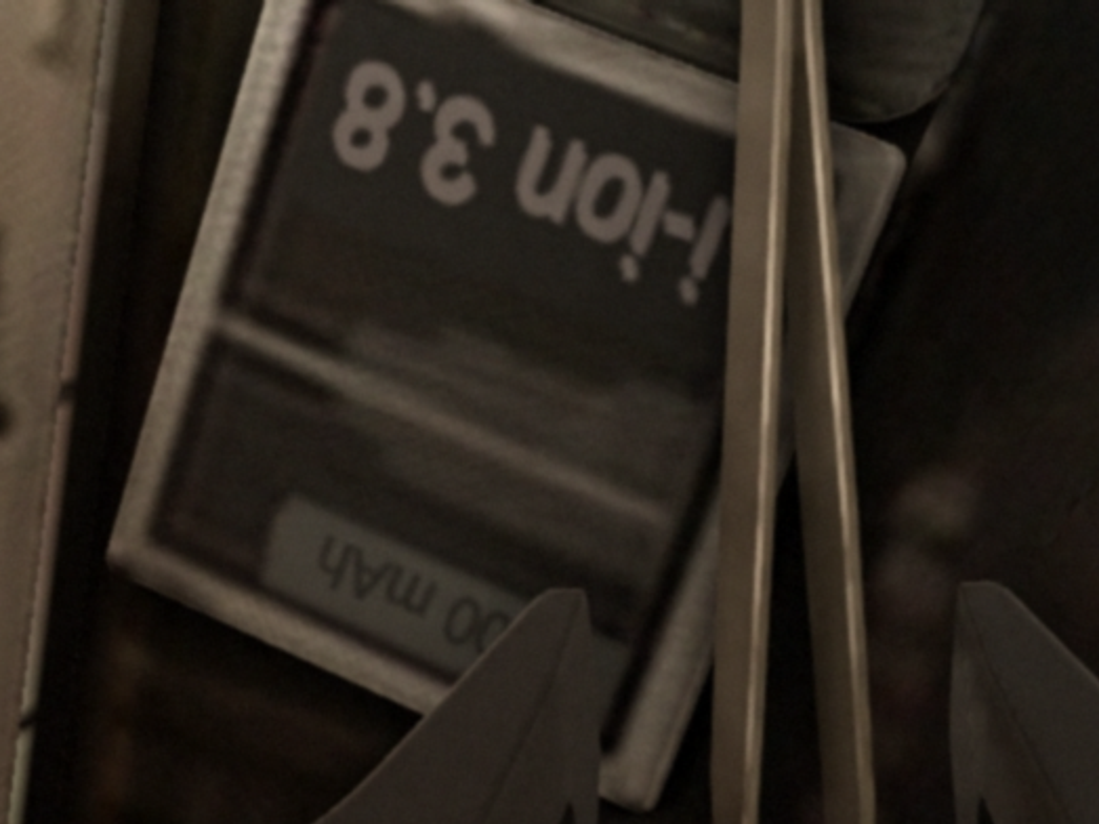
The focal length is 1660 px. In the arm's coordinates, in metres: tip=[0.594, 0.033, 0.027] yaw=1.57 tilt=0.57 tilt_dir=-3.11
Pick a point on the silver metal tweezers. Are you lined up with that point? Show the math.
Silver metal tweezers: at (799, 228)
Going straight down, the gripper lands at: (779, 612)
Error right in the picture ~ 0.002 m
Error up in the picture ~ 0.031 m
Picture right, in the arm's axes = (cos(yaw), sin(yaw)) = (cos(1.57), sin(1.57)) = (0.001, 1.000)
Picture up, in the arm's axes = (-sin(yaw), cos(yaw)) = (-1.000, 0.001)
Move = error right * picture right + error up * picture up = 0.002 * (0.001, 1.000) + 0.031 * (-1.000, 0.001) = (-0.031, 0.002) m
New position = tip + move = (0.594, 0.033) + (-0.031, 0.002) = (0.563, 0.035) m
Length of the move = sqrt((-0.031)**2 + 0.002**2) = 0.031 m
Lined up (within 0.02 m)? 0.031 >= 0.02, so no
